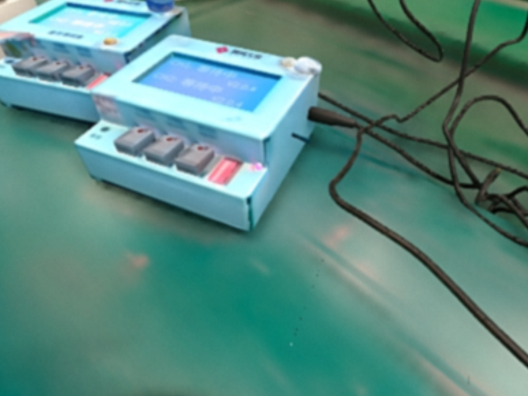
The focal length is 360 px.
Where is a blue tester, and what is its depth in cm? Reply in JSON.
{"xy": [240, 144], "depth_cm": 17.0}
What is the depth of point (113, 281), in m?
0.17
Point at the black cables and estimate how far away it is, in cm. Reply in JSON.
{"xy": [330, 116], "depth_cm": 20.8}
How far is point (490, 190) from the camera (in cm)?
23.4
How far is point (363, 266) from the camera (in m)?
0.18
